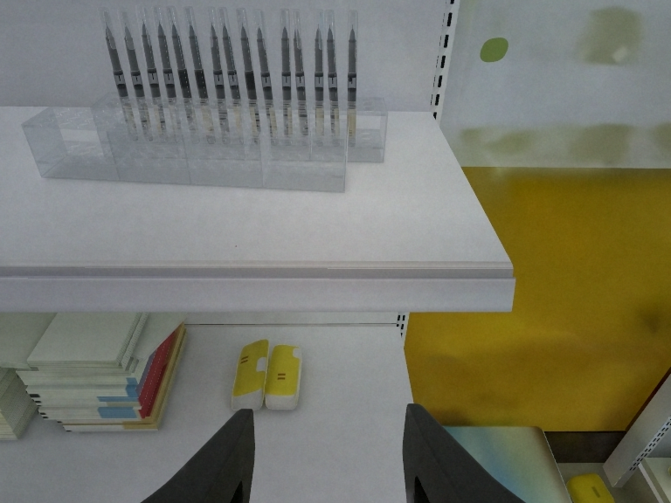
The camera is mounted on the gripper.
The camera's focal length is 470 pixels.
estimated depth of the standing pen at (287, 45) = 0.478 m.
straight-line distance the standing pen at (287, 45) to the clear pen holder at (371, 153) = 0.142 m.
depth at the surface at (608, 272) = 0.970 m.
